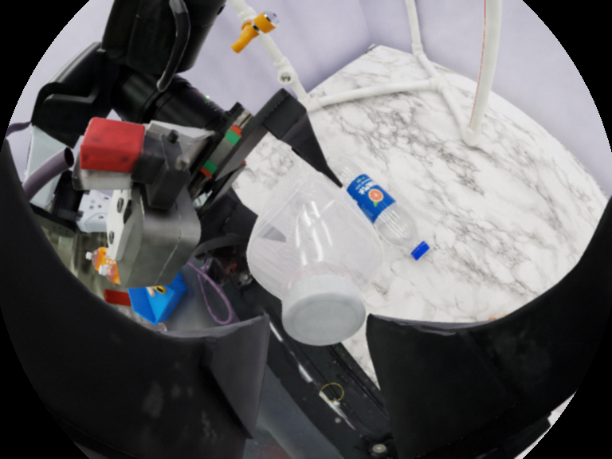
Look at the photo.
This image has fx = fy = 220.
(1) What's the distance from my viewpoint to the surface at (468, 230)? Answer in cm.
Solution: 30.8cm.
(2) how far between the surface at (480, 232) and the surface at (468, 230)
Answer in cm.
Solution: 2.6cm.
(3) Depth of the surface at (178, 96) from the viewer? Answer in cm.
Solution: 11.0cm.
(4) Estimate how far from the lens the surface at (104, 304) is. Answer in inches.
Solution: 0.6in.
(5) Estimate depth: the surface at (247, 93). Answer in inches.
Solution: 20.2in.
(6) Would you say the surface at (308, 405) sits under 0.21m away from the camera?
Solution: No.
